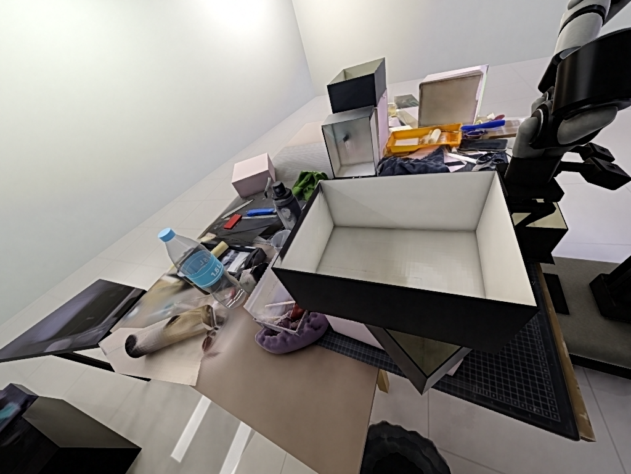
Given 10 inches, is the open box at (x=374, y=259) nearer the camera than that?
No
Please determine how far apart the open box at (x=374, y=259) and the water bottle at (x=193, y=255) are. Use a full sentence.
Going straight from the open box at (x=374, y=259) to the water bottle at (x=193, y=255) covers 16.9 inches.
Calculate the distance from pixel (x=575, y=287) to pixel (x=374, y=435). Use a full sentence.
The direct distance between pixel (x=575, y=287) and pixel (x=374, y=435) works out to 42.3 inches.
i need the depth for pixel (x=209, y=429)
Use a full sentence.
Pixel (x=209, y=429) appears at a camera distance of 44.7 inches.
